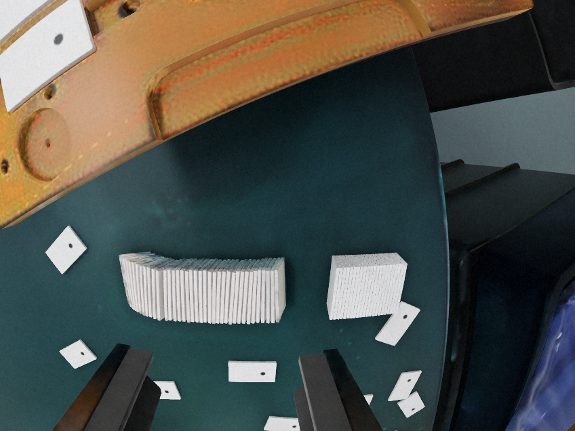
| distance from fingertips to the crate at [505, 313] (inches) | 14 |
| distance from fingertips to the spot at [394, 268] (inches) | 5 |
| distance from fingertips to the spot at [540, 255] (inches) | 14 |
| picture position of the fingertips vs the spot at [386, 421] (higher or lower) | higher |
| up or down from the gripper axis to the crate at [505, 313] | down |
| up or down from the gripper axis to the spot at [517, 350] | down |
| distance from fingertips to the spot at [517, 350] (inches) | 14 |
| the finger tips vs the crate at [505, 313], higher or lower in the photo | lower |
